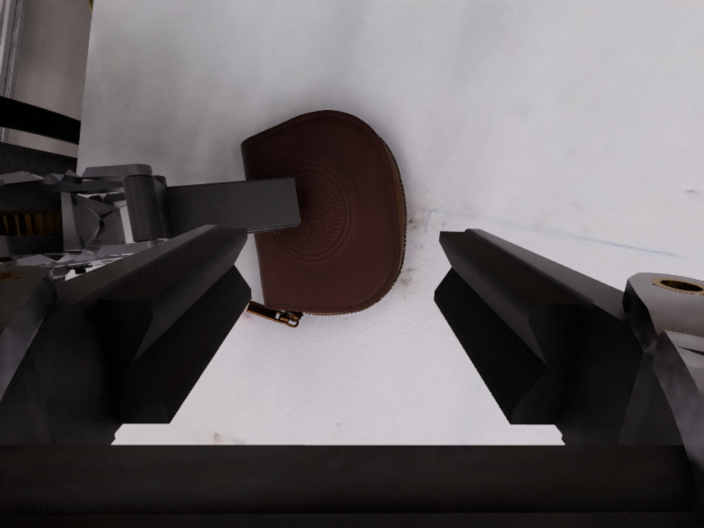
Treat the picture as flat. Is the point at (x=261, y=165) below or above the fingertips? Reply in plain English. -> In the picture, the point at (x=261, y=165) is above the fingertips.
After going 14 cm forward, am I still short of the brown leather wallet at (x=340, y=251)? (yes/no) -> No.
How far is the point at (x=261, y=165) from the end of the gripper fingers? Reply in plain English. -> The gap between the jaw tips and the point at (x=261, y=165) is about 11.2 cm.
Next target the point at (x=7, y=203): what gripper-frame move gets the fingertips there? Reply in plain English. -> Using the gripper's own axes, the move from the fingertips to the point at (x=7, y=203) is 11.4 cm to the left, 1.6 cm up and 1.8 cm forward.
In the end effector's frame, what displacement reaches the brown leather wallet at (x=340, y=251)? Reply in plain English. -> In the end effector's own frame, reaching the brown leather wallet at (x=340, y=251) takes a move of 0.2 cm to the left, 1.8 cm down and 7.9 cm forward.
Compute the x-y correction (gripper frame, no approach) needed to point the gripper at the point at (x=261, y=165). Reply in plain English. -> Aligning the claw with the point at (x=261, y=165) in the gripper's own frame takes 4.5 cm to the left and 2.6 cm up.
